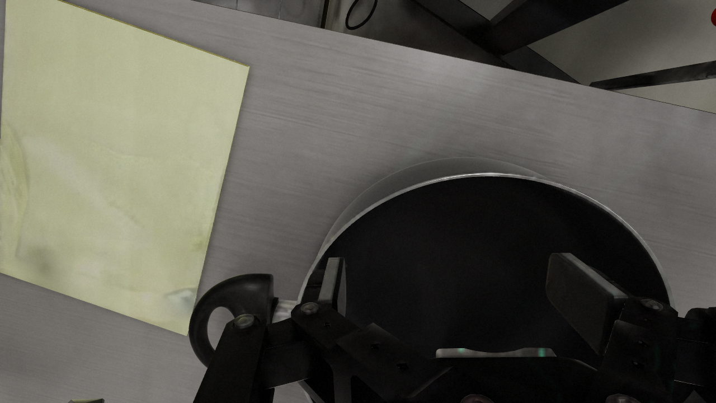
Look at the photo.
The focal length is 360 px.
- Depth reading at point <85, 246>? Answer in meters. A rough figure will do. Tell me briefly.
- Roughly 0.36 meters.
- Of point <456, 266> and point <530, 177>, which is a longer way from the camera? Answer in a sentence.
- My answer is point <456, 266>.
- Out of point <635, 60> and point <309, 85>, which one is the farther away? Answer in a sentence.
- That's point <635, 60>.
